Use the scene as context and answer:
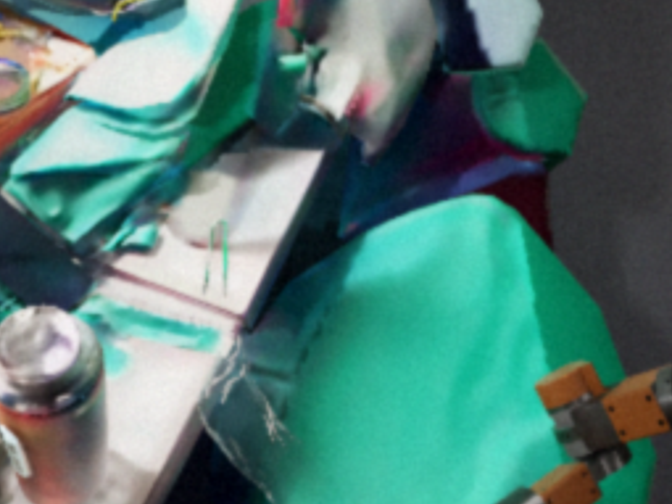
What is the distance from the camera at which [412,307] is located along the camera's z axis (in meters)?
1.284

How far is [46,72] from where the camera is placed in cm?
108.0

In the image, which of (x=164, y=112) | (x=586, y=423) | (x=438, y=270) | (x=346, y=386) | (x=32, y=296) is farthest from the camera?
(x=438, y=270)

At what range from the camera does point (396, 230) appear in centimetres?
138.0

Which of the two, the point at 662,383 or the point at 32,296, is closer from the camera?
the point at 662,383

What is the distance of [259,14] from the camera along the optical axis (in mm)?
1207

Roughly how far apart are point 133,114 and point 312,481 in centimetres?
50.0

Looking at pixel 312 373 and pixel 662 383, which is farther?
pixel 312 373

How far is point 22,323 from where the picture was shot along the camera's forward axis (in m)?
0.699

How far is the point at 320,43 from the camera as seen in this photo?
1.245 meters

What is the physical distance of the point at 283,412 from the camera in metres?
1.180

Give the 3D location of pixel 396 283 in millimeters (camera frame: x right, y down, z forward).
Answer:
(92, 46, 1312)

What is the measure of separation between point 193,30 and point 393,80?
35.0cm

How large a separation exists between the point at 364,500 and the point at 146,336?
33.9cm

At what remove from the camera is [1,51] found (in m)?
1.085

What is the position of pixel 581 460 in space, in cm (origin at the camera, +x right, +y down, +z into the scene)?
(26.3, 22.3, 92.9)

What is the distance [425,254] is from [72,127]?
1.801ft
